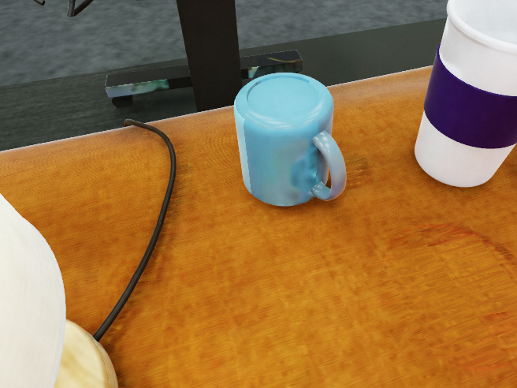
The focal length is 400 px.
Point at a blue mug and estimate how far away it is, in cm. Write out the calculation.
Location: (273, 166)
Edge pixels: (280, 72), (298, 204)
Span in pixels = √((298 − 280)² + (204 − 72)²) = 133 px
Real span ≈ 11.2 cm
Distance from the camera = focal length × real span / span in pixels = 400 × 11.2 / 133 = 33.7 cm
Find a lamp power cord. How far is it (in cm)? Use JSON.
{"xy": [155, 234], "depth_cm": 31.6}
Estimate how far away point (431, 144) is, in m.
0.34
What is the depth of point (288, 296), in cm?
28.5
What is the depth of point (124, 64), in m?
1.39
